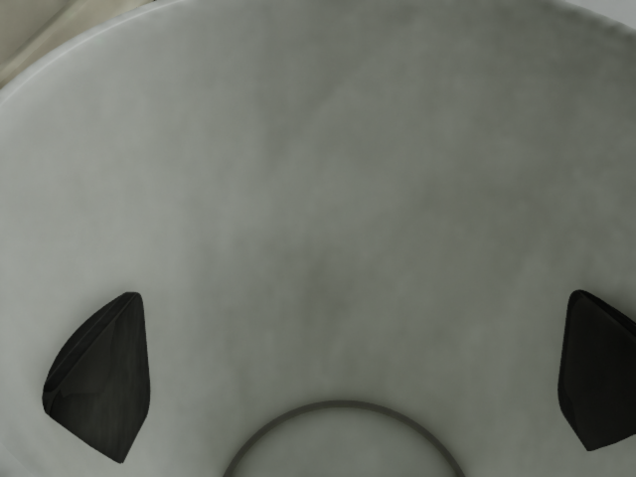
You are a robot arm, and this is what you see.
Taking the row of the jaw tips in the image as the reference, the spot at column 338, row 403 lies below it.
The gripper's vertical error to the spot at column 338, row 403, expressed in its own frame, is 3.9cm down.
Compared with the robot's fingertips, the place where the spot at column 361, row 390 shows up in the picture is lower.
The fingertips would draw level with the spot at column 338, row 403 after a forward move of 4.1cm.
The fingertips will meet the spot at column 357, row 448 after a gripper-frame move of 0.4cm to the right, 4.5cm down and 3.0cm forward.
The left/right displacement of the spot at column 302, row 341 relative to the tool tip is 0.9cm to the left.
